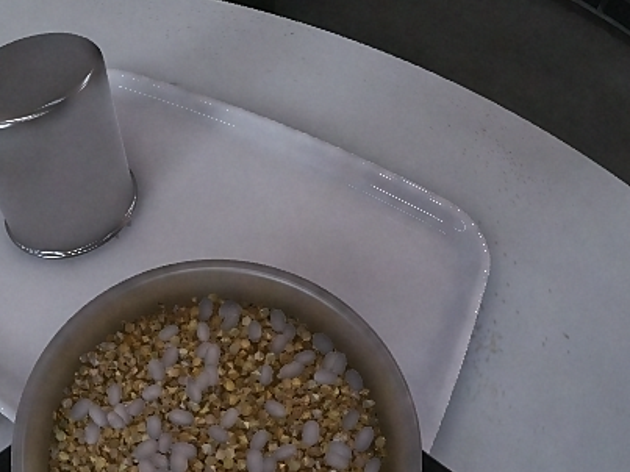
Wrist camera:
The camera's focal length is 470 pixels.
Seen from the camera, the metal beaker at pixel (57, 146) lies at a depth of 14.8 centimeters.
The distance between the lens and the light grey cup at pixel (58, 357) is 6.9 centimeters.
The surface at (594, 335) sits 22.8 centimeters from the camera.
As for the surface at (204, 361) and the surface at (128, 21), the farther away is the surface at (128, 21).
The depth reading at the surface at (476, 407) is 19.1 centimeters.
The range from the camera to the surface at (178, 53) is 30.3 centimeters.
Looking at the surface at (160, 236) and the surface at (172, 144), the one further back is the surface at (172, 144).
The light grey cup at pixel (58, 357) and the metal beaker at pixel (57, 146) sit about 10.6 centimeters from each other.
